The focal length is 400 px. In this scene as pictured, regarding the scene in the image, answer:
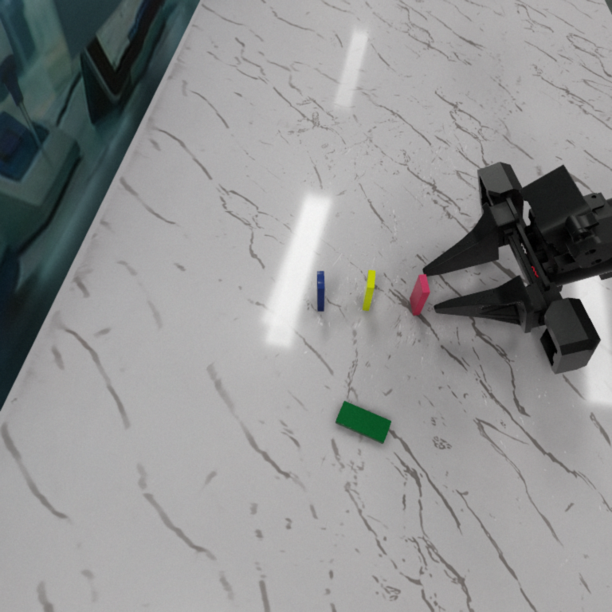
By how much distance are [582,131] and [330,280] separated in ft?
1.317

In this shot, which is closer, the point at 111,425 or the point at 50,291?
the point at 111,425

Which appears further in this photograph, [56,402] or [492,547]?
[56,402]

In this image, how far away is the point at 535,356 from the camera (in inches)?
14.69

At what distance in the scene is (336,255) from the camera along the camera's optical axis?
1.431 ft

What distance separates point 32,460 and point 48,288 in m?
0.480

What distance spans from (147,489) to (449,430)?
25.5 centimetres

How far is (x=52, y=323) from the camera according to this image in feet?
1.324

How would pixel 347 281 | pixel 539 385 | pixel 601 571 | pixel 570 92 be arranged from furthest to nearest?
pixel 570 92, pixel 347 281, pixel 539 385, pixel 601 571

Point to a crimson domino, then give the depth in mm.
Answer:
(421,296), 364 mm

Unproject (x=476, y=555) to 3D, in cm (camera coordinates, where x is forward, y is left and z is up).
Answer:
(29.9, -12.7, -18.5)

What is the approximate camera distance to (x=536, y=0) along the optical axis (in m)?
0.686

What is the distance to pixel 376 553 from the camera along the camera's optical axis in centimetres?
30.1

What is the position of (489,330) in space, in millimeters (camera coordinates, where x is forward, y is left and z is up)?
(387, -177, -23)

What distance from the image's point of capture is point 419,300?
0.372 m

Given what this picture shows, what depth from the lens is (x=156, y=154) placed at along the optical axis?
522 mm

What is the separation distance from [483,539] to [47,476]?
13.81 inches

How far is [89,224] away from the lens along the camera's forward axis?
0.818 meters

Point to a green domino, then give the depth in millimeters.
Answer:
[364, 418], 343 millimeters
